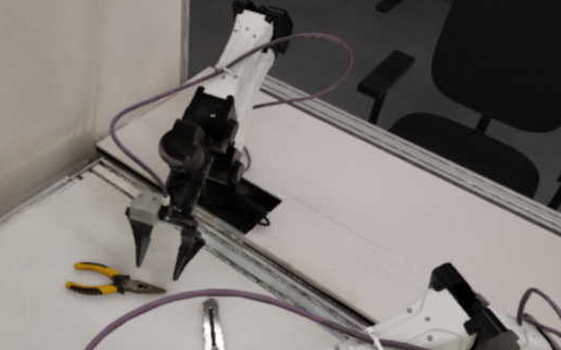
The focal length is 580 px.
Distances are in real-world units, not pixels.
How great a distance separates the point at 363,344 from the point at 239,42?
0.579 meters

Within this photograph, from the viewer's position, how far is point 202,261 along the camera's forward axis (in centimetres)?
104.9

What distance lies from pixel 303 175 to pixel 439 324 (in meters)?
0.687

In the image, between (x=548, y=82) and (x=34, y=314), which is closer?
(x=34, y=314)

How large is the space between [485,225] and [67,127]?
0.866 meters

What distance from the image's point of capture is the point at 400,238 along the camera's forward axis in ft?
3.757

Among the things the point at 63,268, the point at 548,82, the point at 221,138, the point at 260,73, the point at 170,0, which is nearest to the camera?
the point at 221,138

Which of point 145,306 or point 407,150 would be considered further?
point 407,150

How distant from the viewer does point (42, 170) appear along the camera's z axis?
111.9 cm

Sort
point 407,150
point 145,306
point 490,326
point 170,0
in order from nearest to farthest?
point 145,306
point 490,326
point 170,0
point 407,150

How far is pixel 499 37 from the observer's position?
1.762 meters

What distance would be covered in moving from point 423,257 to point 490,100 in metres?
0.917

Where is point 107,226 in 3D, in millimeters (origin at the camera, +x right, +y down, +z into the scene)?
(-325, 97, 1079)

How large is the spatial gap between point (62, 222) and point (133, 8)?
446 mm

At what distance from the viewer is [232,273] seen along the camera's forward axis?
3.409 ft

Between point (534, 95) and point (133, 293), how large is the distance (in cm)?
136.5

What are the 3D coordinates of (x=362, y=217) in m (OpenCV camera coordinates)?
(0.164, 0.086, 1.172)

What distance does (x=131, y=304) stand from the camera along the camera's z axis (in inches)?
37.91

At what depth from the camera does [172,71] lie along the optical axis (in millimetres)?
1376

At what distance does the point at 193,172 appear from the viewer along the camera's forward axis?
0.879 meters

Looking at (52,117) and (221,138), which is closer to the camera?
(221,138)

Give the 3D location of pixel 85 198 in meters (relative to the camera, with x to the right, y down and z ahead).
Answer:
(-0.382, 0.046, 1.123)

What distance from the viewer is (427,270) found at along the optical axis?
109.4 cm
